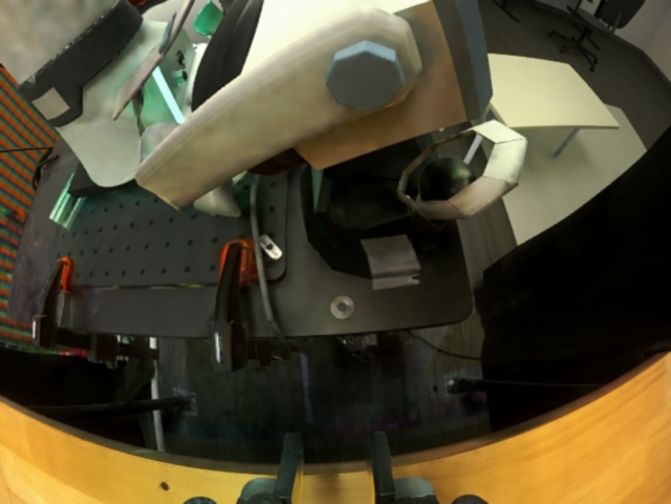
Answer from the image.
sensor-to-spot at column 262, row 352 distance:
26 centimeters
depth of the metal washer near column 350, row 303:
23 centimeters
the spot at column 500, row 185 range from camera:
14 centimeters
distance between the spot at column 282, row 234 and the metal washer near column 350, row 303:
8 centimeters
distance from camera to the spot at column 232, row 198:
20 centimeters
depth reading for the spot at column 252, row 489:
7 centimeters
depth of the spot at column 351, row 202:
26 centimeters
